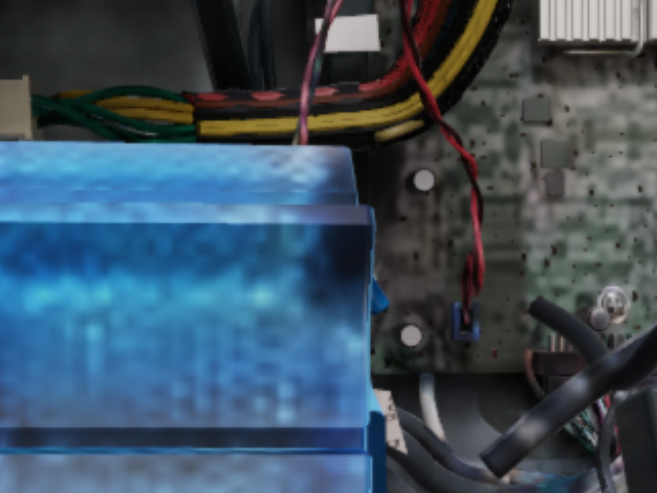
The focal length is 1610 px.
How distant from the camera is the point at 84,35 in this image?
0.360 m

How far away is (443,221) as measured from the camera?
351 mm

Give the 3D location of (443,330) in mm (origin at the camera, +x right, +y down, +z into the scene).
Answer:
(25, 18, 350)

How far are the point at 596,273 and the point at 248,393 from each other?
11.56 inches

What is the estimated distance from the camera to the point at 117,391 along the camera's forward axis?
0.216 ft

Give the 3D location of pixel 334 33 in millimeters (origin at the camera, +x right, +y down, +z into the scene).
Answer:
(1, -39, 302)

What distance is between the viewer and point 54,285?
0.065 metres

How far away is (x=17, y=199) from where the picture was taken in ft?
0.231

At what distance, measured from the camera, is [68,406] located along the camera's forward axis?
66 mm

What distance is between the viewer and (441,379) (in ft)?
1.189

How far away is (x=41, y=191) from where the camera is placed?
0.232 ft

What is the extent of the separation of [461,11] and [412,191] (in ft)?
0.213

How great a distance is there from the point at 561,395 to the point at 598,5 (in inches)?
4.36

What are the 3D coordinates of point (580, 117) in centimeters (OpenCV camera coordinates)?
(5.4, -2.8, 35.4)

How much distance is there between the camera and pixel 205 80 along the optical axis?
14.27 inches
